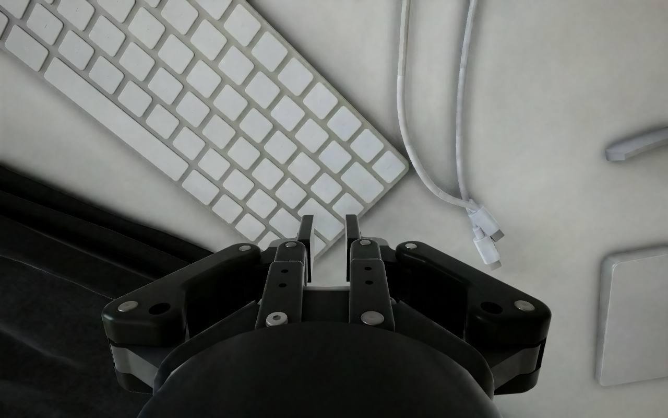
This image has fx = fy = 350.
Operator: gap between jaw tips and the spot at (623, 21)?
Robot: 21 cm.
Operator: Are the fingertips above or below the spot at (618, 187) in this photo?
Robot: Below.
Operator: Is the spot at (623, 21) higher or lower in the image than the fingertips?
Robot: Higher.
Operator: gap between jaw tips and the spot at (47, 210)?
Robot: 17 cm.
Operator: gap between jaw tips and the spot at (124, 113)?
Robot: 14 cm.
